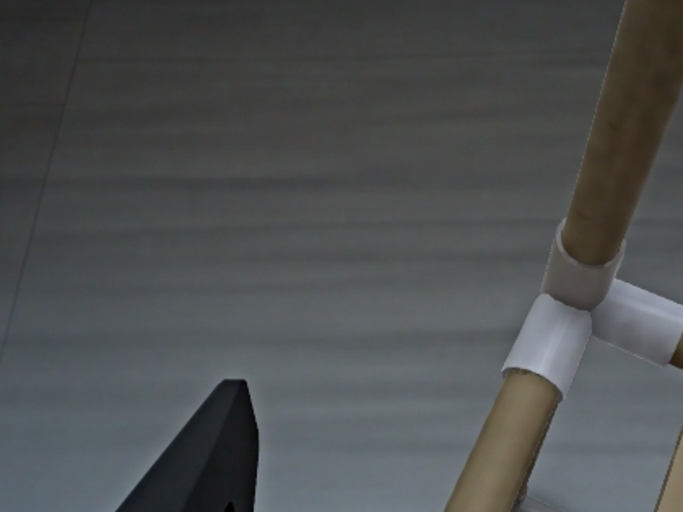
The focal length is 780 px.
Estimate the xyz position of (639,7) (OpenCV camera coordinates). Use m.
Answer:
(0.059, -0.049, 0.150)

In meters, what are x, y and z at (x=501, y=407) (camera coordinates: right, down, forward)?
(0.048, 0.046, 0.233)

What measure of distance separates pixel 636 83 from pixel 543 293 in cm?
10.3

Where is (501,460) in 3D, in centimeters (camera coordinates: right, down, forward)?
(4.6, 5.9, 22.3)

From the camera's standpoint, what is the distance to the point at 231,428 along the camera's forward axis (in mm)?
95

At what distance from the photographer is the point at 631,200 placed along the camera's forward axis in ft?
0.65

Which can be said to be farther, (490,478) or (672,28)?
(490,478)

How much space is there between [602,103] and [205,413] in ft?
0.41

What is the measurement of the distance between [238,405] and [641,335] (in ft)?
0.59

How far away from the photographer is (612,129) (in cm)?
17.8

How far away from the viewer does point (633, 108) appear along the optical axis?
0.17 meters

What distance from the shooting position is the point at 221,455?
91mm

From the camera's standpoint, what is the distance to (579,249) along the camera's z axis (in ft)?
0.72

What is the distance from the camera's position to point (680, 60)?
0.510 ft

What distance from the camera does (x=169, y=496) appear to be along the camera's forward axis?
80mm

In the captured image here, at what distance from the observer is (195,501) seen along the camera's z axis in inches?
3.21

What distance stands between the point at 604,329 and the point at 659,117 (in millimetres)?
95

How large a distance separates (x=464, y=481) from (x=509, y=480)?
0.043 feet
